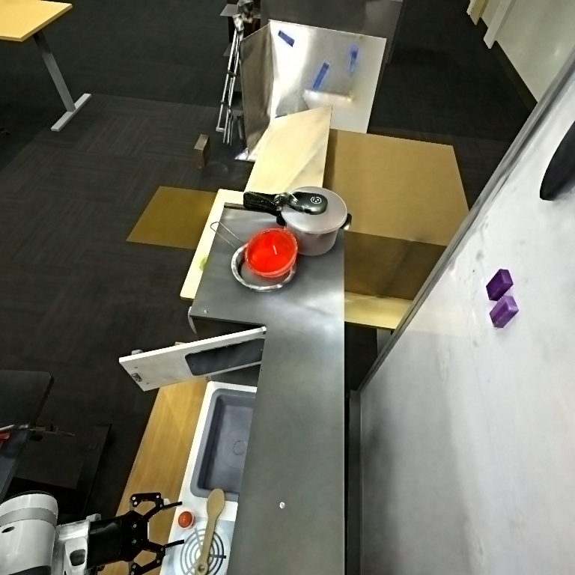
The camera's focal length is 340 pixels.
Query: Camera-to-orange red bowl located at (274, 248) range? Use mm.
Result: ~716 millimetres.
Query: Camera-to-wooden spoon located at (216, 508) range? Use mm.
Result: ~761 millimetres.
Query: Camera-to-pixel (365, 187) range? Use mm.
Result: ~1240 millimetres.
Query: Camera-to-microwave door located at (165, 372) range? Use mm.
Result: ~667 millimetres.
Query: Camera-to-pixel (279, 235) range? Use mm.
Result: ~696 millimetres.
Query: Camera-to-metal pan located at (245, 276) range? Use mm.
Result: ~694 millimetres.
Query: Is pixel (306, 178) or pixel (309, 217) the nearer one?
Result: Pixel (309, 217).
